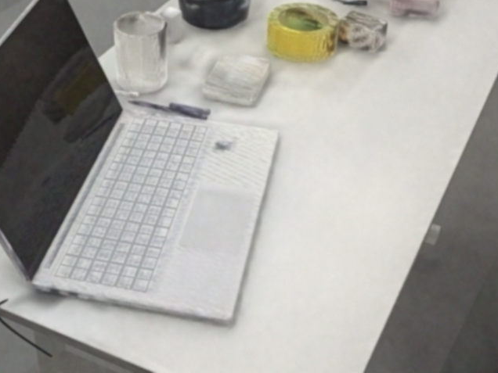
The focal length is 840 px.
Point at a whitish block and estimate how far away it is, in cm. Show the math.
Location: (225, 77)
Opposite edges: (210, 73), (263, 83)
Apparent size = √((263 − 210)² + (83 − 73)²) = 54 px
Physical size ≈ 8.5 cm
Depth = focal length × physical size ÷ apparent size = 840 × 8.5 ÷ 54 = 132.2 cm
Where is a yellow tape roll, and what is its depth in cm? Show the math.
Location: (316, 34)
Opposite edges: (267, 29), (337, 36)
Apparent size = √((337 − 267)² + (36 − 29)²) = 70 px
Physical size ≈ 11.7 cm
Depth = focal length × physical size ÷ apparent size = 840 × 11.7 ÷ 70 = 140.4 cm
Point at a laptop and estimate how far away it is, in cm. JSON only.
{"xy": [16, 145], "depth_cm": 98.8}
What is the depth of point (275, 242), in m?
1.036
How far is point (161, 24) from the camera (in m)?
1.301
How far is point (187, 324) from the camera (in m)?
0.928
